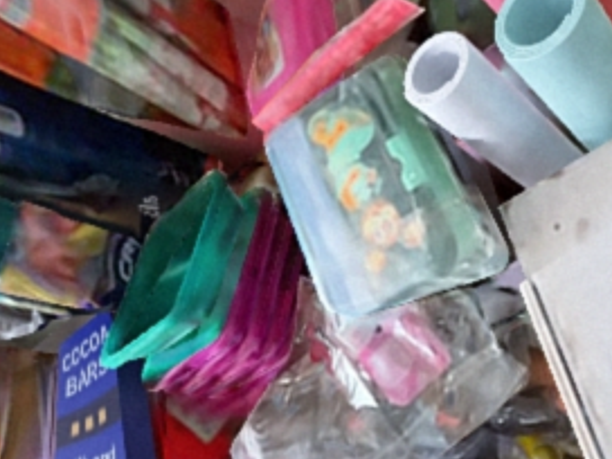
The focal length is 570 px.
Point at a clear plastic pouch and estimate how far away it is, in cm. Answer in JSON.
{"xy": [401, 174], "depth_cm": 33.8}
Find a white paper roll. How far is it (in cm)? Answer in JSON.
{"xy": [509, 118], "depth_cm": 31.9}
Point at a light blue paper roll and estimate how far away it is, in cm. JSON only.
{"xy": [561, 37], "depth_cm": 25.2}
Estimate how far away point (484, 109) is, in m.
0.30
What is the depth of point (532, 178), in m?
0.37
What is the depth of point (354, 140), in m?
0.36
